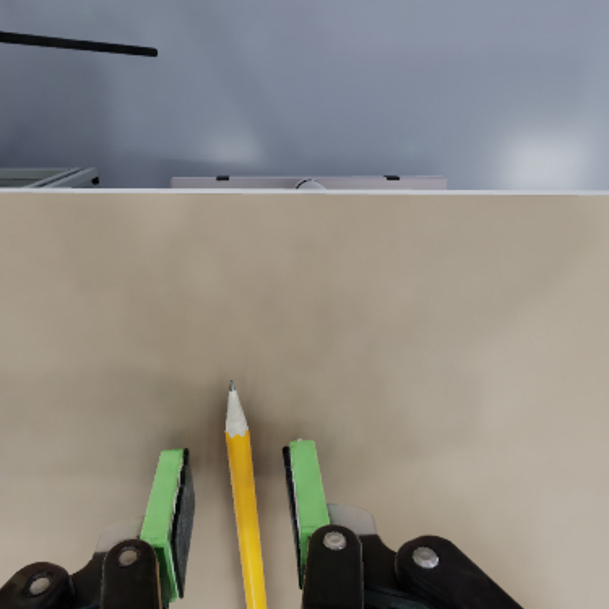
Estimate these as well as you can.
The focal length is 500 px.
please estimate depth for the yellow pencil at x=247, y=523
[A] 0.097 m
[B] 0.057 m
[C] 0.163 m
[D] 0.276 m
C
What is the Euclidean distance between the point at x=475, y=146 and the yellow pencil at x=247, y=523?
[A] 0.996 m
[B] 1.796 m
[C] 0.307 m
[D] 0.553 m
A
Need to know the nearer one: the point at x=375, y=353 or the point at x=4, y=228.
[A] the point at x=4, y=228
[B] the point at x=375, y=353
A
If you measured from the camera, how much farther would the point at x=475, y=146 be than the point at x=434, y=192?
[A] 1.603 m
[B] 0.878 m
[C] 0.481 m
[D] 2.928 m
B
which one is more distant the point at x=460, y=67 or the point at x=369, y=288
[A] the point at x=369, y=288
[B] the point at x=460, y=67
B
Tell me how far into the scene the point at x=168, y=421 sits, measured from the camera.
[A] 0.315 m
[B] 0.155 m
B
